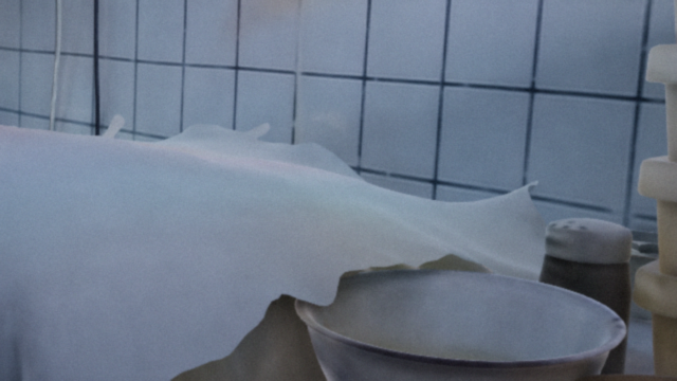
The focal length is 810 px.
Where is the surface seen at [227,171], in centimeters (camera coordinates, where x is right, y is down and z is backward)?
(-6.2, -1.0, -45.6)

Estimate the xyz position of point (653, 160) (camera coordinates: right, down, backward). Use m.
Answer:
(0.160, -0.015, -0.411)

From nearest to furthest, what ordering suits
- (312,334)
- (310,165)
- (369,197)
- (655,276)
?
(312,334)
(655,276)
(369,197)
(310,165)

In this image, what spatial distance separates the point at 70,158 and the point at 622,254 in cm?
29.4

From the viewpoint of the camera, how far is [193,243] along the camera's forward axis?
1.223 feet

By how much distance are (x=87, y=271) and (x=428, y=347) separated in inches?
7.30

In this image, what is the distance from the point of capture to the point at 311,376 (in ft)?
1.293

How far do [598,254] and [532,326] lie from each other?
0.057 meters

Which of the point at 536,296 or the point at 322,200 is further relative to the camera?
the point at 322,200

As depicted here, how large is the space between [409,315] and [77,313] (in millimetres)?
185

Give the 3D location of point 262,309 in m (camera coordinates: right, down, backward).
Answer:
(-0.032, 0.051, -0.344)

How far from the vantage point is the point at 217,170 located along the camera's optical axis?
450 millimetres

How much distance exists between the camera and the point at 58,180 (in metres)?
0.381

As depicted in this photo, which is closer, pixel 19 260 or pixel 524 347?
pixel 19 260

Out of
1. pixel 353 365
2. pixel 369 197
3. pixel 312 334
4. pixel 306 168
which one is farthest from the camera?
pixel 306 168

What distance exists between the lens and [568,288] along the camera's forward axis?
44.0 centimetres

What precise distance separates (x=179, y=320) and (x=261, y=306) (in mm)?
35

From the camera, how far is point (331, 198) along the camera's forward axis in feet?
1.556

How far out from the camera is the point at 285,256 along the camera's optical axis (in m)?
0.387

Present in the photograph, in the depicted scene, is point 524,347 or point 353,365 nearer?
point 353,365

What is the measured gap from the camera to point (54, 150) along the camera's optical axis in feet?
1.331

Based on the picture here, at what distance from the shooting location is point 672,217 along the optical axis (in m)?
0.407

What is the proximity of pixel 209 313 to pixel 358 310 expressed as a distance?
10.2cm
